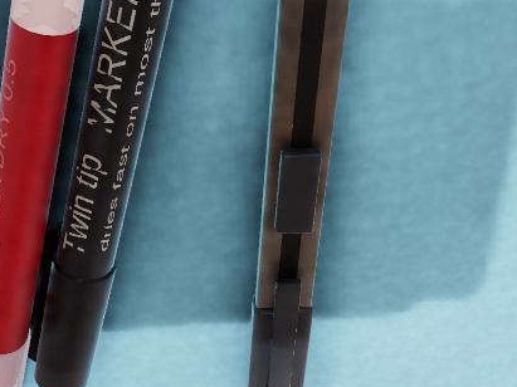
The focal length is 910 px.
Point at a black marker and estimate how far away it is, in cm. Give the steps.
Location: (118, 34)
Endpoints: (92, 57), (157, 71)
Size in the image = √((157 − 92)² + (71 − 57)²) = 66 px
Real size ≈ 1.0 cm
Distance from the camera = focal length × real size / size in the image = 910 × 1.0 / 66 = 13.8 cm
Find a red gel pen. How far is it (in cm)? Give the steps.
Location: (20, 152)
Endpoints: (0, 98), (66, 108)
Size in the image = √((66 − 0)² + (108 − 98)²) = 67 px
Real size ≈ 1.0 cm
Distance from the camera = focal length × real size / size in the image = 910 × 1.0 / 67 = 13.6 cm
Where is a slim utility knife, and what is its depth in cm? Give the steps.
Location: (292, 162)
Endpoints: (271, 79), (339, 85)
Size in the image = √((339 − 271)² + (85 − 79)²) = 68 px
Real size ≈ 1.1 cm
Distance from the camera = focal length × real size / size in the image = 910 × 1.1 / 68 = 14.7 cm
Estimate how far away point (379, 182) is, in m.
0.170
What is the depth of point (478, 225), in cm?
17.9
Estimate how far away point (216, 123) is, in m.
0.159
